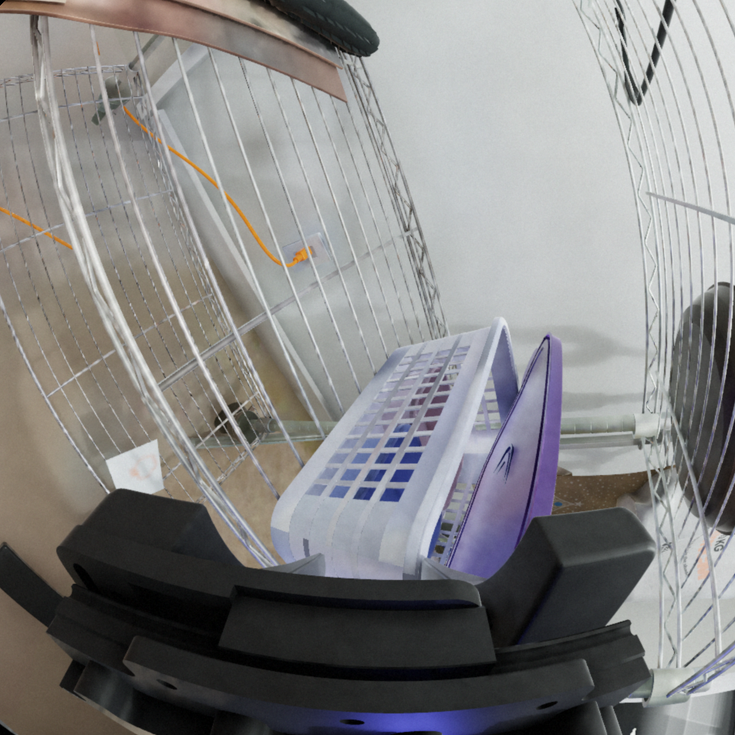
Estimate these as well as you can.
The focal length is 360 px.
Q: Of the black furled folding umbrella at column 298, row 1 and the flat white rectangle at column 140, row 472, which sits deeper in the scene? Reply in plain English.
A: The flat white rectangle is the more distant one.
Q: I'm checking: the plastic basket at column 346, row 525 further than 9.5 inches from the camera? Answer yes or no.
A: No.
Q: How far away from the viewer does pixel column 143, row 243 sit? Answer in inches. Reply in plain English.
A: 30.1 inches or so.
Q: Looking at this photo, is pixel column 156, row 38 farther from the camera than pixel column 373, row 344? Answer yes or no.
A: No.
